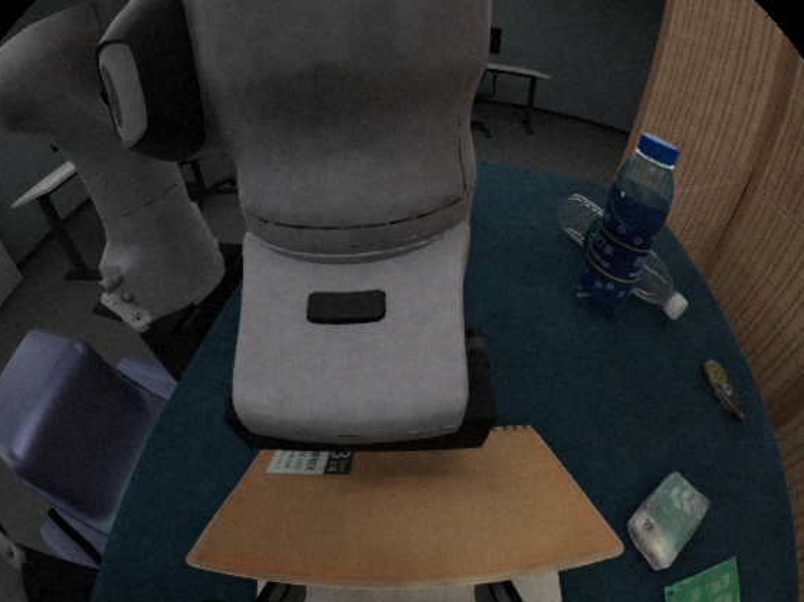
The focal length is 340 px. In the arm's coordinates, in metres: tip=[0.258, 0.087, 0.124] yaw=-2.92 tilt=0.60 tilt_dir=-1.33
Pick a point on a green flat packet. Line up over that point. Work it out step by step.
Green flat packet: at (682, 594)
Where the gripper would land: (392, 577)
Offset right in the picture ≈ 0.236 m
Offset up in the picture ≈ -0.060 m
Picture right, in the arm's axes = (cos(yaw), sin(yaw)) = (cos(-2.92), sin(-2.92)) = (-0.976, -0.220)
Picture up, in the arm's axes = (-sin(yaw), cos(yaw)) = (0.220, -0.976)
Move = offset right × picture right + offset up × picture up = 0.236 × (-0.976, -0.220) + (-0.060) × (0.220, -0.976) = (-0.244, 0.007) m
New position = tip + move = (0.258, 0.087) + (-0.244, 0.007) = (0.014, 0.094) m
Distance to move = √((-0.244)² + 0.007²) = 0.244 m
Already lined up (within 0.02 m)? 0.244 ≥ 0.02, so no
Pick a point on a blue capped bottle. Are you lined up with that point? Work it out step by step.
Blue capped bottle: at (613, 242)
Where the gripper would land: (392, 577)
Offset right in the picture ≈ 0.224 m
Offset up in the picture ≈ 0.264 m
Picture right, in the arm's axes = (cos(yaw), sin(yaw)) = (cos(-2.92), sin(-2.92)) = (-0.976, -0.220)
Picture up, in the arm's axes = (-sin(yaw), cos(yaw)) = (0.220, -0.976)
Move = offset right × picture right + offset up × picture up = 0.224 × (-0.976, -0.220) + 0.264 × (0.220, -0.976) = (-0.161, -0.307) m
New position = tip + move = (0.258, 0.087) + (-0.161, -0.307) = (0.097, -0.220) m
Distance to move = √((-0.161)² + (-0.307)²) = 0.347 m
Lined up (within 0.02 m)? 0.347 ≥ 0.02, so no
